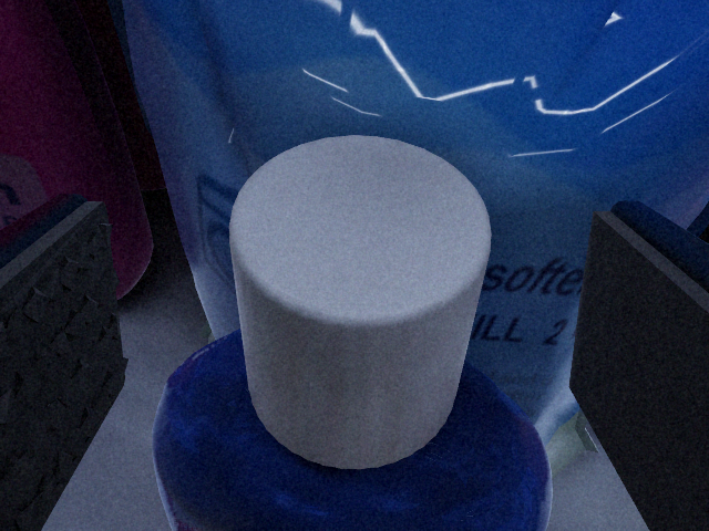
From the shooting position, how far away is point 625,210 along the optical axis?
83 mm

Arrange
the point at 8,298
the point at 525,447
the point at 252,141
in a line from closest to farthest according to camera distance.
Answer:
the point at 8,298
the point at 525,447
the point at 252,141

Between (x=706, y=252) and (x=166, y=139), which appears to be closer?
(x=706, y=252)

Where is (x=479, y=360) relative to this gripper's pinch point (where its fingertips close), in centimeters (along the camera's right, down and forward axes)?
(2.8, 1.6, 6.5)

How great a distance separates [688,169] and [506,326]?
4.5cm

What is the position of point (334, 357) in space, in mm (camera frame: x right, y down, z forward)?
(-2, 10, 77)

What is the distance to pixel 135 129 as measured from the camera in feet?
0.98

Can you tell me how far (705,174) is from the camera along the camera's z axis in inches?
4.93

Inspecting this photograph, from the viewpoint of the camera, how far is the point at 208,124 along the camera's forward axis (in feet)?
0.47

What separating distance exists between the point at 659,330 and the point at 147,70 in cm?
12.5

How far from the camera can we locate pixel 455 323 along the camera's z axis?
0.08m

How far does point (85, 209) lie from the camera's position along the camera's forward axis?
8.1cm

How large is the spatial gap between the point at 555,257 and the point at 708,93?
36mm

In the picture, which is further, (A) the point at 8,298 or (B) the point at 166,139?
(B) the point at 166,139

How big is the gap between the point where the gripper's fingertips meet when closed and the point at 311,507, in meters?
0.03

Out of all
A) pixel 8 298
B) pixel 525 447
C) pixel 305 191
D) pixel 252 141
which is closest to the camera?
pixel 8 298

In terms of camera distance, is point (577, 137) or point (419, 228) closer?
point (419, 228)

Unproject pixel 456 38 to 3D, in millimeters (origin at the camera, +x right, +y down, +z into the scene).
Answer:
(16, -37, 115)

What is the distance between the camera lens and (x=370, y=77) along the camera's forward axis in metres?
0.12

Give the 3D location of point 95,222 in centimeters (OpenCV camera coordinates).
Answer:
(-3.0, -0.5, 8.2)

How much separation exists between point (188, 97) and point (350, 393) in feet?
0.28

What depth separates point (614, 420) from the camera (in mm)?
78

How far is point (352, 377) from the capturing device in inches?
3.11

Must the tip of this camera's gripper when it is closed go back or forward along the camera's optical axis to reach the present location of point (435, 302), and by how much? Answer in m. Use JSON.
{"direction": "back", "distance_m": 0.017}

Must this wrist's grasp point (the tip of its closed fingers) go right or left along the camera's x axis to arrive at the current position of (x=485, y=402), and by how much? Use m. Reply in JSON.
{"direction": "right", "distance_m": 0.020}

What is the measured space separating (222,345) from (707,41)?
3.49 inches

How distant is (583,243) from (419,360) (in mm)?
59
